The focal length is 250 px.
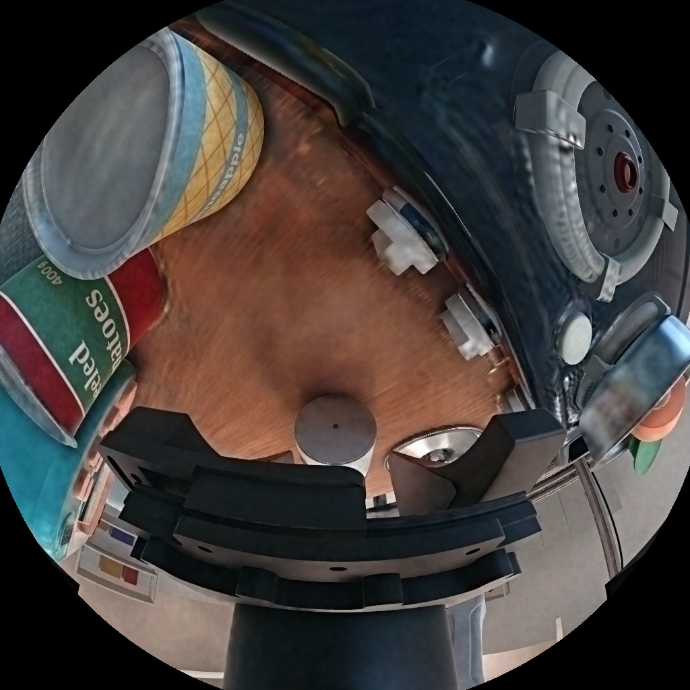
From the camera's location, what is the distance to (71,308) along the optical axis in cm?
4.7

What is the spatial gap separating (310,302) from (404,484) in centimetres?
10.0

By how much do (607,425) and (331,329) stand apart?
140 millimetres

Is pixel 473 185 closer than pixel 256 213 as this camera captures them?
Yes

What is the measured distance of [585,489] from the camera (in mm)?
224

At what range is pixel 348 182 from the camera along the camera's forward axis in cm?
7.8

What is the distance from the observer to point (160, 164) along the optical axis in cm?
2.7

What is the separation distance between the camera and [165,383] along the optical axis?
0.14m

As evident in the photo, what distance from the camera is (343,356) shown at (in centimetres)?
13.0

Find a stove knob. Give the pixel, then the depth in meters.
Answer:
(401, 255), 0.065 meters

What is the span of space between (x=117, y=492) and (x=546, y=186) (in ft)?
1.79

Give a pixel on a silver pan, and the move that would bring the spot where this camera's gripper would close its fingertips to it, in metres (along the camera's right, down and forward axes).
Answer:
(599, 425), offset (0.118, -0.035, -0.082)

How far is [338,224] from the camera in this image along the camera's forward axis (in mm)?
88

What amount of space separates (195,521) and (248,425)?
15.9cm

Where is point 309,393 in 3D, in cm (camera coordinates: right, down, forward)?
(-2.1, 2.9, 14.8)

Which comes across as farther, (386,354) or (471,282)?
(386,354)

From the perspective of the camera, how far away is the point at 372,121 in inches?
1.40

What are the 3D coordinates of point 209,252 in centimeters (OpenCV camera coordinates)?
(-5.8, -4.0, 9.2)

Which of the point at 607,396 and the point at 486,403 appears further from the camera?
the point at 486,403

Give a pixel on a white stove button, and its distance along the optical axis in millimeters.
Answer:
(569, 350), 70 millimeters
